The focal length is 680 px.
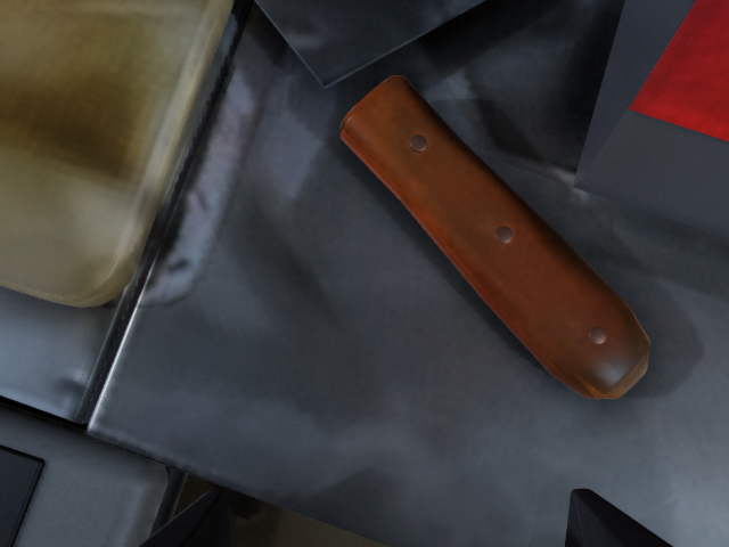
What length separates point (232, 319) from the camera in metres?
0.22

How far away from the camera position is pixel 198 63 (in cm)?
21.9

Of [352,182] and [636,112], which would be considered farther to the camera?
[352,182]

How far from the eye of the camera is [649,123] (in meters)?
0.18

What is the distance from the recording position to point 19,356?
0.712 ft

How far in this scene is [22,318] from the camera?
219 millimetres

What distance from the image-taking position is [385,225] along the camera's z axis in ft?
0.74

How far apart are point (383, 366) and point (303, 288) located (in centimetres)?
3.6

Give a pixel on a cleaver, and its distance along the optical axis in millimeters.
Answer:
[517, 243], 204 millimeters

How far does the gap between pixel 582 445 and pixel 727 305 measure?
68 millimetres

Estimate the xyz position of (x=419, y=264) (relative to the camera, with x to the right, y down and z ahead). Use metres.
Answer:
(0.018, -0.003, 0.225)

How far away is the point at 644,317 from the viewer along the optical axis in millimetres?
225

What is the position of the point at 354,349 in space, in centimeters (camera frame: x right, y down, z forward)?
(-0.3, 2.5, 22.0)

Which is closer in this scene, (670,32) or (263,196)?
(670,32)

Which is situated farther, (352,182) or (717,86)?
(352,182)

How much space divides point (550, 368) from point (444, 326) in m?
0.04

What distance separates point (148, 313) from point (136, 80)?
0.07m

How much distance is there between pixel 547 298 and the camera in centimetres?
20.3
